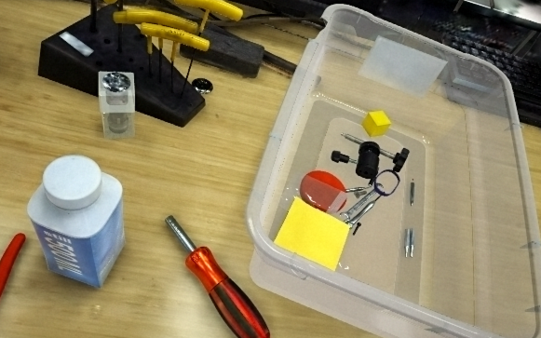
distance camera the small yellow block near x=370, y=123
A rough figure will do. -> About 60 centimetres.
Please compute the straight-line distance between the point at x=78, y=23 and the point at x=276, y=80. A rough figure will do. -> About 29 centimetres.
I need the actual distance from the point at x=278, y=296 to the small yellow block near x=370, y=123, not the on-screen one. A rough figure will do. -> About 30 centimetres.
How far off is the point at x=245, y=41 from whoever took this picture? A rough figure will do. -> About 62 centimetres.
